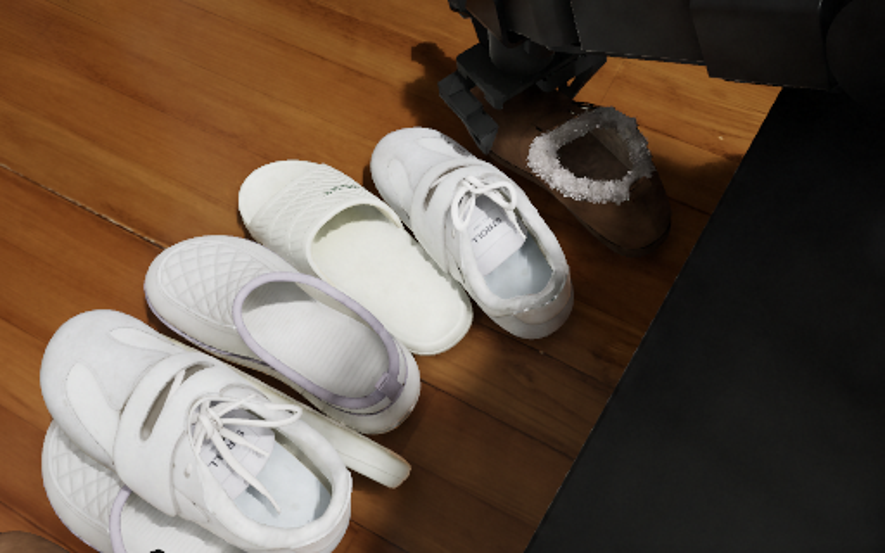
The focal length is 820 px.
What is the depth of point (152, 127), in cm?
87.5
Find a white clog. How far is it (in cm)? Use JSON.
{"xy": [313, 344], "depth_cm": 70.8}
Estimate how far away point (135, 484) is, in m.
0.553
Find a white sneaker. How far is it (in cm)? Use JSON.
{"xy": [253, 446], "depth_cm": 56.7}
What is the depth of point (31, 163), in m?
0.867
